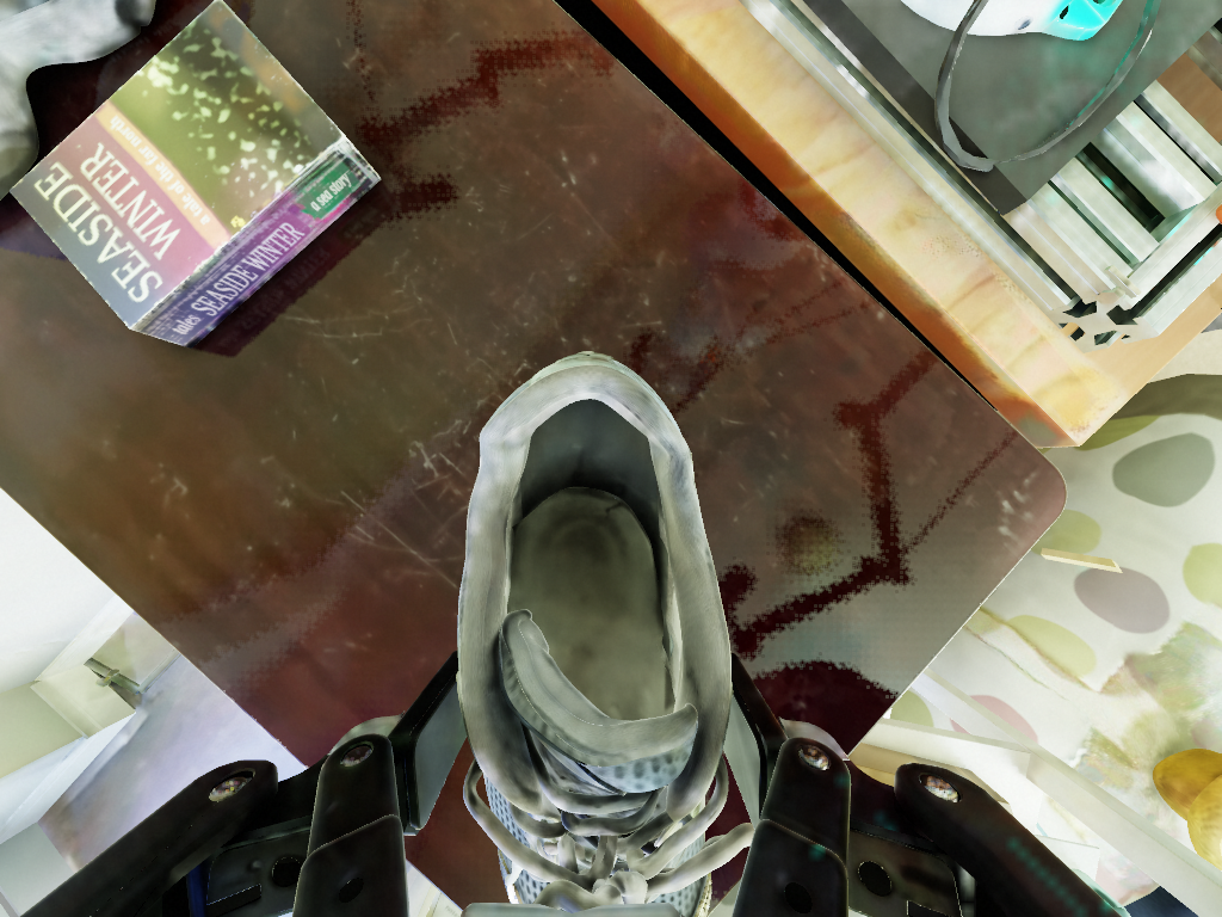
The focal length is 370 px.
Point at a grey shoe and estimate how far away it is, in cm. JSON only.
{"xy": [563, 623], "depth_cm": 16.4}
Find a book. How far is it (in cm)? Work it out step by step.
Pixel: (193, 205)
Opposite edges: (87, 279), (300, 87)
Size in the image = √((300 − 87)² + (279 − 87)²) = 287 px
True size ≈ 16.6 cm
Depth = focal length × true size ÷ size in the image = 370 × 16.6 ÷ 287 = 21.4 cm
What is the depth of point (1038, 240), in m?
0.232
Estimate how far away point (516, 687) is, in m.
0.089
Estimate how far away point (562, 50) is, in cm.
24.6
